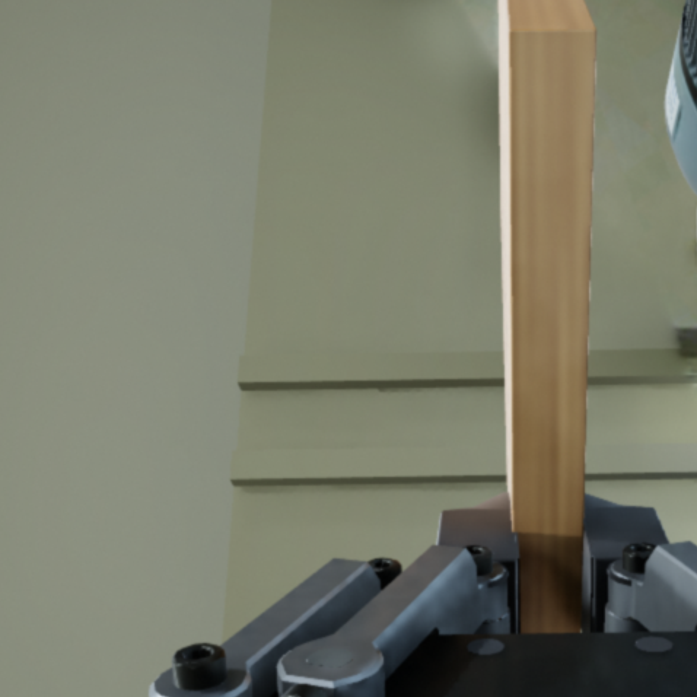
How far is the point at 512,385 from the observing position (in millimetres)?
173

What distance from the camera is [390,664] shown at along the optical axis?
0.429ft

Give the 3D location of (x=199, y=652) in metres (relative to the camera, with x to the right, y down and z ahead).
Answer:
(-0.015, 0.031, 0.121)

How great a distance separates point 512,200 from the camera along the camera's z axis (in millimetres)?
161

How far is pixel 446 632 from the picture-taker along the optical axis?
0.147 m

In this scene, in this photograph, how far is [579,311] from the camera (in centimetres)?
16.7

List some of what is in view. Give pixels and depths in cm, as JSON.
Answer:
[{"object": "tan board", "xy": [546, 95], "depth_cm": 15.4}]

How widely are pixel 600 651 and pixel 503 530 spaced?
5.1cm

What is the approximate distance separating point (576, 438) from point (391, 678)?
58 mm

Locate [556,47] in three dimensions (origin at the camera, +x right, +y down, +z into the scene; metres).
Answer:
(0.027, -0.039, 0.152)

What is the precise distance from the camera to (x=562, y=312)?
0.548 ft

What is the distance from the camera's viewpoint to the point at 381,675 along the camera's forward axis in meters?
0.122

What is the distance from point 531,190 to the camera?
0.160 metres
